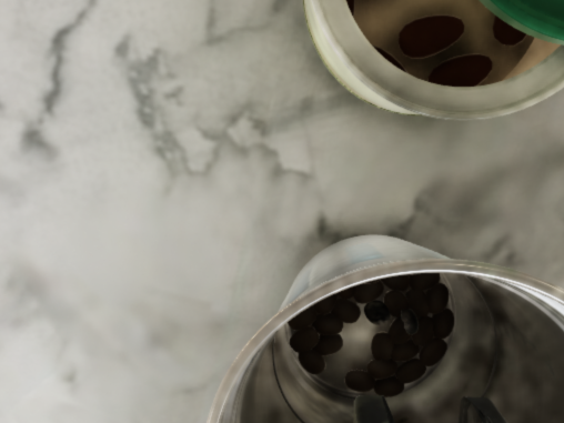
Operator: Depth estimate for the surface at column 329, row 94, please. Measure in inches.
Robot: roughly 9.7 inches
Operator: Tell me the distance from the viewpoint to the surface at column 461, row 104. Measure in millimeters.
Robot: roughly 186 millimeters
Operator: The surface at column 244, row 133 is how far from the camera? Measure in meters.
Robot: roughly 0.248 meters
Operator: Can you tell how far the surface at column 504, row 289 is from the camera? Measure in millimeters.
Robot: roughly 153 millimeters
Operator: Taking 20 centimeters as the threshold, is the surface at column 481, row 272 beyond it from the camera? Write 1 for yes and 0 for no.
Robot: 0
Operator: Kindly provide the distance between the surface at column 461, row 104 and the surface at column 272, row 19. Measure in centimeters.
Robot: roughly 8.5 centimeters
